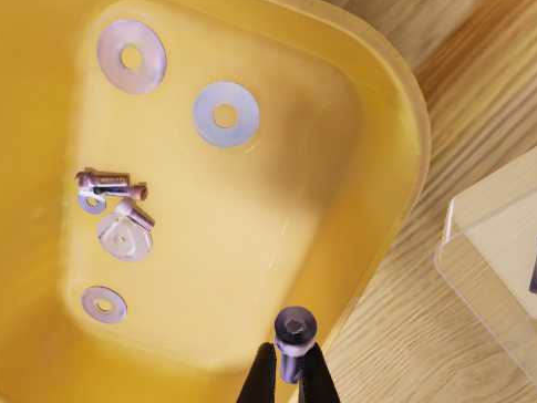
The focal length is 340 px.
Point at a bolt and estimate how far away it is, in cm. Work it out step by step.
Location: (123, 210)
Endpoints: (118, 203), (151, 229)
Span in pixels = √((151 - 118)² + (229 - 203)²) = 42 px
Physical span ≈ 2.3 cm
Depth = focal length · physical span / span in pixels = 340 · 2.3 / 42 = 18.6 cm
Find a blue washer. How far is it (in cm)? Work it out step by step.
Location: (240, 136)
Endpoints: (201, 90), (250, 139)
Span in pixels = √((250 - 201)² + (139 - 90)²) = 69 px
Physical span ≈ 3.2 cm
Depth = focal length · physical span / span in pixels = 340 · 3.2 / 69 = 15.8 cm
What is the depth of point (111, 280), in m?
0.217
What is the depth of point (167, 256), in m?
0.204
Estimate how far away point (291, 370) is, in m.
0.091
